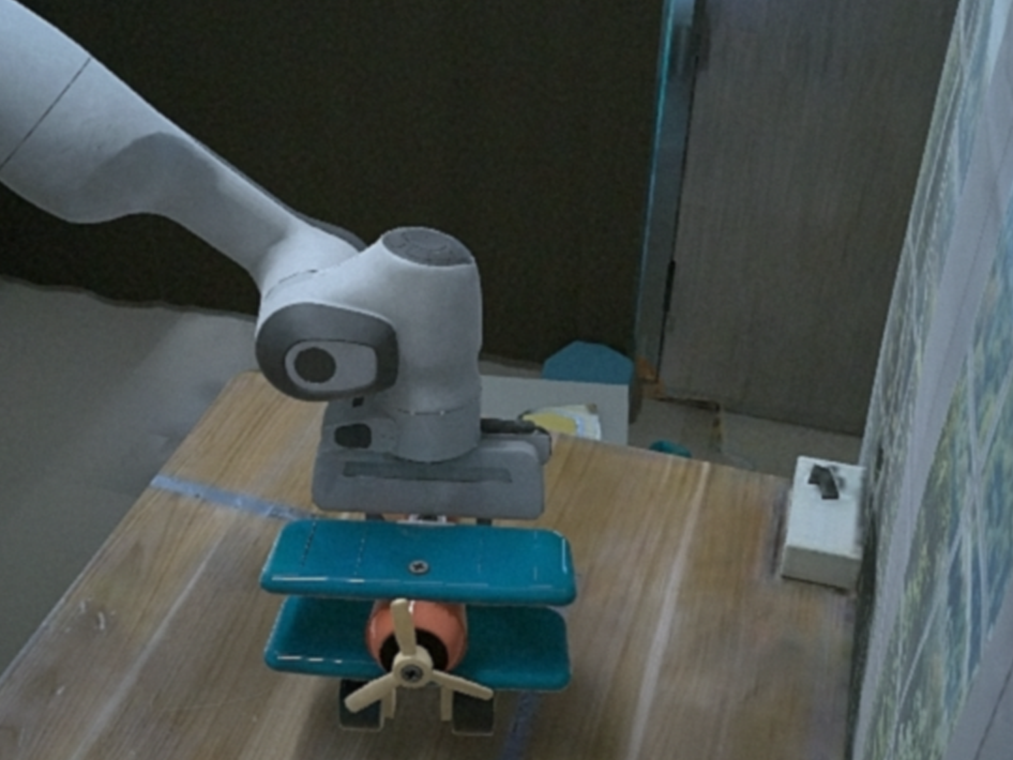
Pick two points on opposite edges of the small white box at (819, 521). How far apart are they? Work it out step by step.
Actual span ≈ 7.3 cm
Edge pixels: (788, 517), (864, 528)
Span in pixels = √((864 − 788)² + (528 − 517)²) = 77 px
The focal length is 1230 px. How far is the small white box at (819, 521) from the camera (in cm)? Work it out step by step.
Distance = focal length × actual span ÷ span in pixels = 1230 × 7.3 ÷ 77 = 116.6 cm
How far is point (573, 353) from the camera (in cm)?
278.2
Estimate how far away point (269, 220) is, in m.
1.010
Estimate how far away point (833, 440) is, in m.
2.733
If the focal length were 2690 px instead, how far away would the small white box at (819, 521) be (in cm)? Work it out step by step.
Distance = focal length × actual span ÷ span in pixels = 2690 × 7.3 ÷ 77 = 255.0 cm
